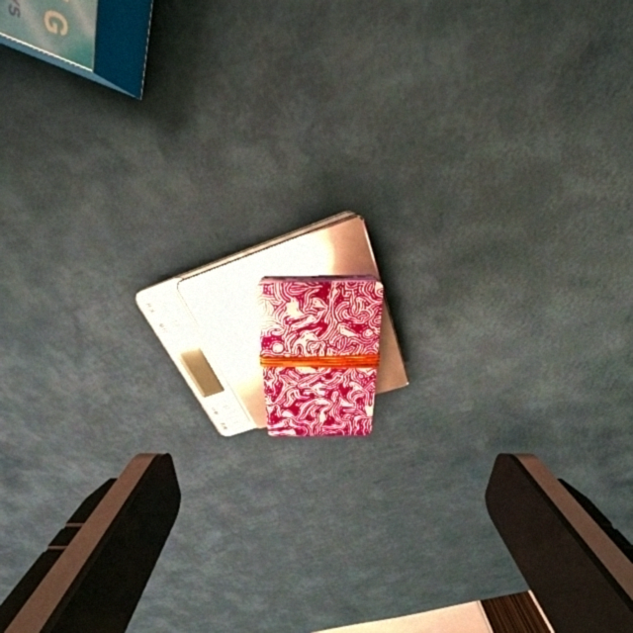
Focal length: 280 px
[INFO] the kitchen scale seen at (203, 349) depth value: 0.159 m.
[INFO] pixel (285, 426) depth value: 0.155 m.
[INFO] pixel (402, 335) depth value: 0.173 m.
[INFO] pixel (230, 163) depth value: 0.137 m.
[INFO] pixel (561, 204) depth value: 0.146 m.
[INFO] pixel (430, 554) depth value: 0.256 m.
